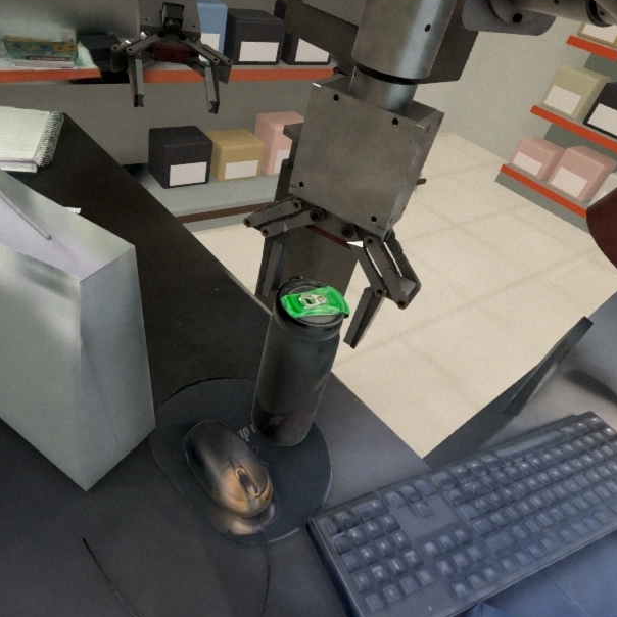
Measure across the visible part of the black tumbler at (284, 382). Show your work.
Real span: about 6.7 cm
Edge pixels: (258, 375), (322, 392)
Apparent span = sqrt((322 - 258)^2 + (392 - 375)^2) = 66 px
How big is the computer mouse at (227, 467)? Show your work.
Real span: about 11.0 cm
Edge pixels: (194, 426), (262, 510)
Apparent span = sqrt((262 - 194)^2 + (510 - 426)^2) = 108 px
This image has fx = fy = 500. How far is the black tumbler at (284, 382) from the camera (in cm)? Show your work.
Depth = focal length * real span / apparent span = 500 * 6.7 / 66 = 50.8 cm
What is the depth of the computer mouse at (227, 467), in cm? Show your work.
Depth = focal length * real span / apparent span = 500 * 11.0 / 108 = 50.9 cm
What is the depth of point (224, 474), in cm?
48.2
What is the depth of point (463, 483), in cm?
52.7
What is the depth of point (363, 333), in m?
0.423
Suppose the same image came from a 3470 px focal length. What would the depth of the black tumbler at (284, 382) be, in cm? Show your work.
Depth = focal length * real span / apparent span = 3470 * 6.7 / 66 = 352.3 cm
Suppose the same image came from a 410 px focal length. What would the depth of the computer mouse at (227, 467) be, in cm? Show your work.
Depth = focal length * real span / apparent span = 410 * 11.0 / 108 = 41.8 cm
